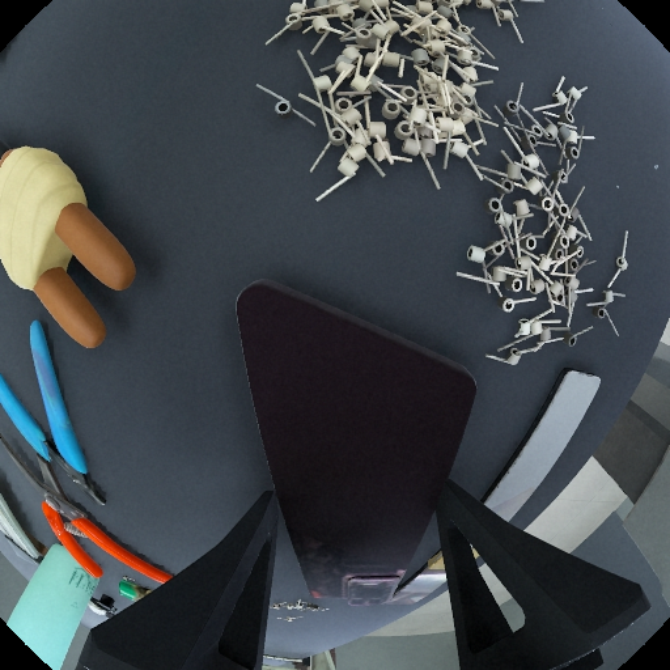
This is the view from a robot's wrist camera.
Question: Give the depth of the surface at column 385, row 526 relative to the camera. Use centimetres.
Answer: 9.6

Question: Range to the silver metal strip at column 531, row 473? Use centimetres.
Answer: 10.1

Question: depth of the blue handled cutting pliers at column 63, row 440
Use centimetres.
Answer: 9.2

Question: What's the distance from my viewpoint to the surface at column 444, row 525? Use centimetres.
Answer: 8.3

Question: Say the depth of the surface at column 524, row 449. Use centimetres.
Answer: 9.6

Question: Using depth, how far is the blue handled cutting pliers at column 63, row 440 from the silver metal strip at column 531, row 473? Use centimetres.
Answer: 21.0

